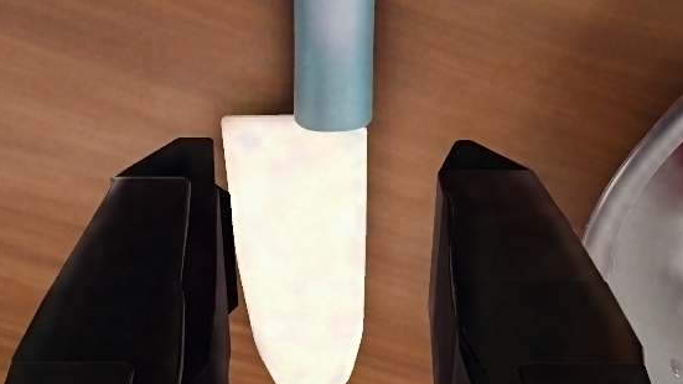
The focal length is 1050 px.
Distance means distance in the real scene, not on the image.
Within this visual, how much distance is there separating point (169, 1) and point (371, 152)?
47 millimetres

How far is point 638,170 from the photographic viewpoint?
0.163 meters

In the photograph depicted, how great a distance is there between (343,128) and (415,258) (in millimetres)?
43

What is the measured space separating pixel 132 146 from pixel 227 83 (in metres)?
0.023

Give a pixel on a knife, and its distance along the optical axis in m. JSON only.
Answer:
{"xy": [291, 255], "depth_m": 0.207}

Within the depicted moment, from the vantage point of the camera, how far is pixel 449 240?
10.7 cm

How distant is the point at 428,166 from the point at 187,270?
10.4cm

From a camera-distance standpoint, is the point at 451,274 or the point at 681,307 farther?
the point at 681,307

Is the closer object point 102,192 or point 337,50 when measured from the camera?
point 337,50

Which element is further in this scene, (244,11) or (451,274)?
(244,11)

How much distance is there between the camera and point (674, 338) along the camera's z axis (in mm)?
208

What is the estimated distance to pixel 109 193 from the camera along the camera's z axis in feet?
0.358

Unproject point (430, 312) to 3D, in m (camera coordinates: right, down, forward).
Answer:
(0.011, 0.015, 0.127)

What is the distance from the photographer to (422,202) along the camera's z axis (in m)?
0.205

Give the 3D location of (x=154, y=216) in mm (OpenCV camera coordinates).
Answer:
(-19, 2, 106)

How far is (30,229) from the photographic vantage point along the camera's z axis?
0.207 meters

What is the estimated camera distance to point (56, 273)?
0.214 m

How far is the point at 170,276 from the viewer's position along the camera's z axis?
100mm
